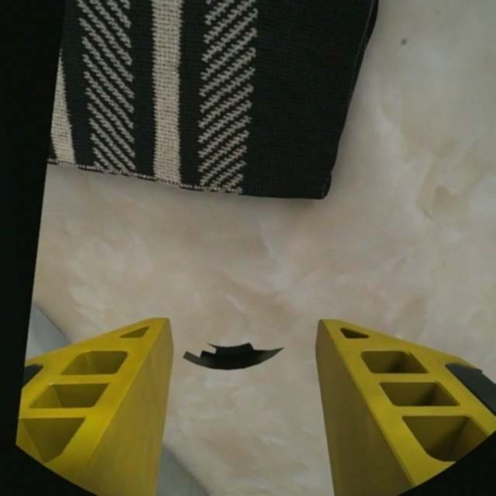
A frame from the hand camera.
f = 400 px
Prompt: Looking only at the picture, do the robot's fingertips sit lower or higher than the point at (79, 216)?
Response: lower

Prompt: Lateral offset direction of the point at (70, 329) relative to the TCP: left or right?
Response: left

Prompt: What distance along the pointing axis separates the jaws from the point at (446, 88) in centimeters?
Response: around 6.8cm

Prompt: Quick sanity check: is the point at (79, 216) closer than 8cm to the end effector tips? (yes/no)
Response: no

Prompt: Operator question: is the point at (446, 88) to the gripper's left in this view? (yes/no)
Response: no

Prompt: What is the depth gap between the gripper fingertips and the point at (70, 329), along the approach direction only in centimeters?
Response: around 9.3cm

